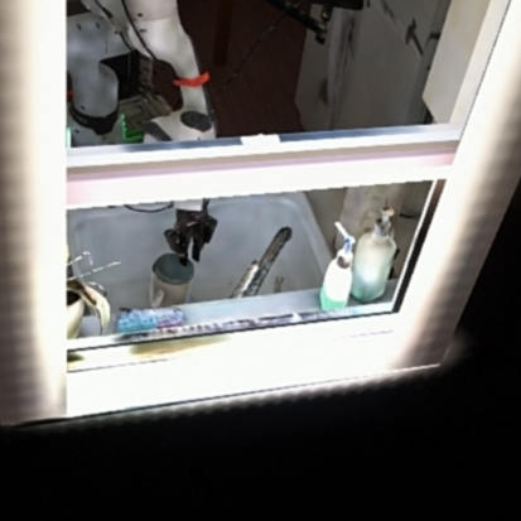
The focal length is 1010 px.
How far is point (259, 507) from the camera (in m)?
2.16
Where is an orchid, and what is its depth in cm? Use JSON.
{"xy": [93, 302], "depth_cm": 170.1}
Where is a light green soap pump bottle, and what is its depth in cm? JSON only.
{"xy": [375, 261], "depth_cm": 184.5}
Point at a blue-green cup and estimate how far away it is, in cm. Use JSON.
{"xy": [174, 270], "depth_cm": 238.9}
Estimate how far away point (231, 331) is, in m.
1.77
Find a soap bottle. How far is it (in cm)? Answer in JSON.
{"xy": [342, 274], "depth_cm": 182.5}
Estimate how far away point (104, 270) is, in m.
2.47
